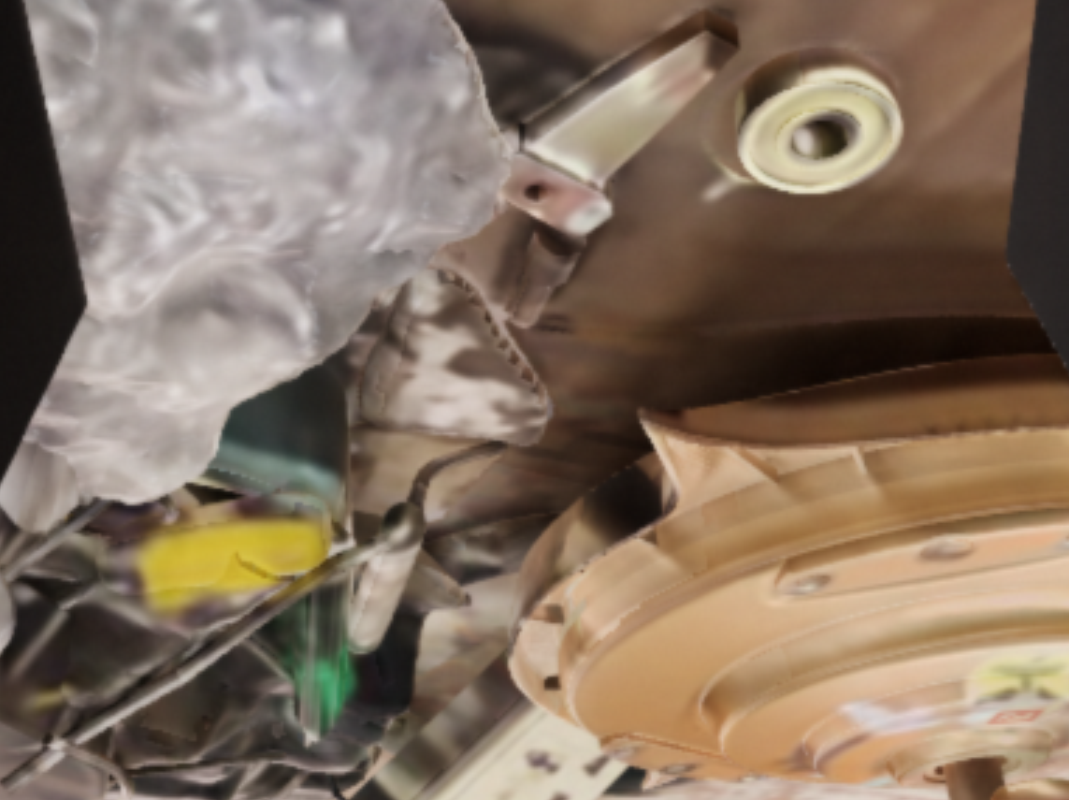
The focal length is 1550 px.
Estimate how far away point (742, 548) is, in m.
0.352
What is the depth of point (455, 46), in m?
0.274
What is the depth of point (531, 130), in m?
0.319
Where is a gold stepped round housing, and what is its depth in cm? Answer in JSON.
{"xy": [879, 638], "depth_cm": 36.8}
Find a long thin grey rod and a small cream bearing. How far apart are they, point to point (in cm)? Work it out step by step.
Long thin grey rod: at (256, 621), depth ~ 35.2 cm
Small cream bearing: at (854, 91), depth ~ 30.1 cm
Gap in the image plane ~ 17.1 cm
Depth gap = 35.2 - 30.1 = 5.1 cm
Distance = sqrt(gap in the image plane**2 + depth gap**2) = sqrt(17.1**2 + 5.1**2) = 17.8 cm
